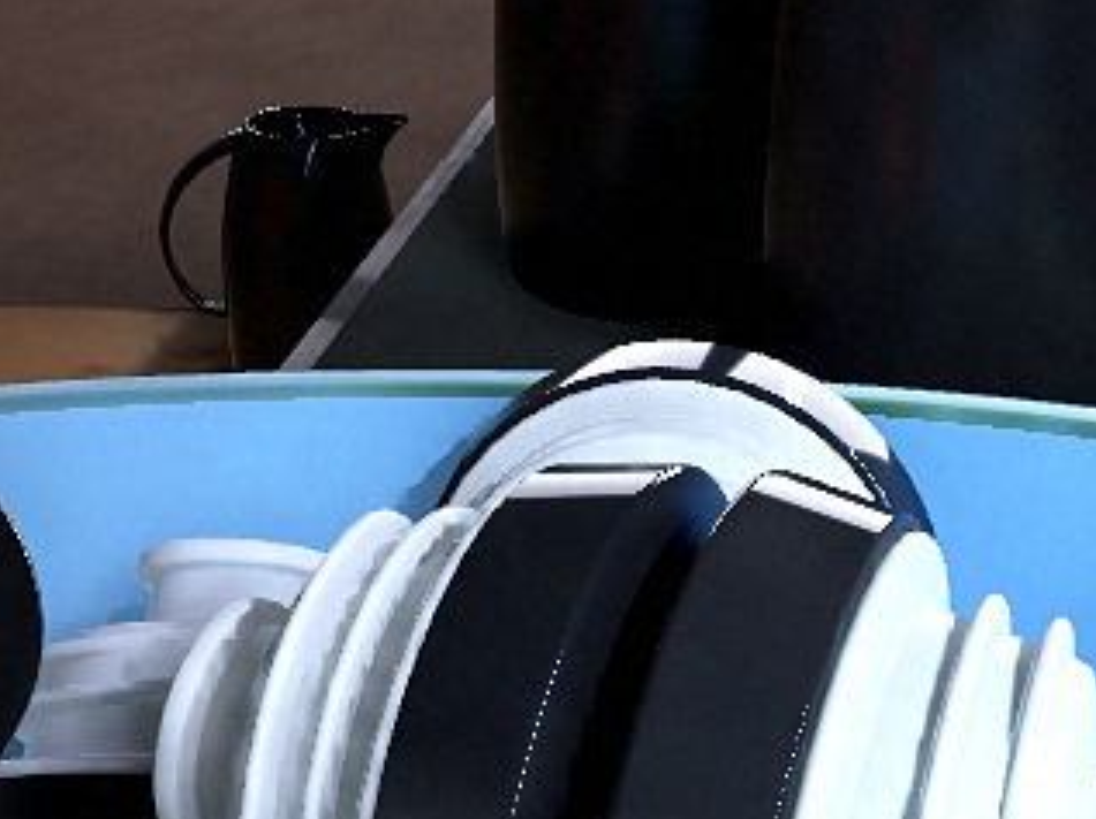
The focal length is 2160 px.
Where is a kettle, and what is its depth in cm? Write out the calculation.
Position in the image: (326, 164)
Edge pixels: (197, 310), (353, 110)
Size in the image = √((353 − 197)² + (310 − 110)²) = 254 px
Real size ≈ 17.0 cm
Distance from the camera = focal length × real size / size in the image = 2160 × 17.0 / 254 = 144.6 cm
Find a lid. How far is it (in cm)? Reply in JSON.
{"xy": [828, 723], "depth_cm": 19.6}
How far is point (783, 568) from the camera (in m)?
0.20
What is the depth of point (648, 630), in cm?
21.7
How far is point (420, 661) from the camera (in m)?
0.20
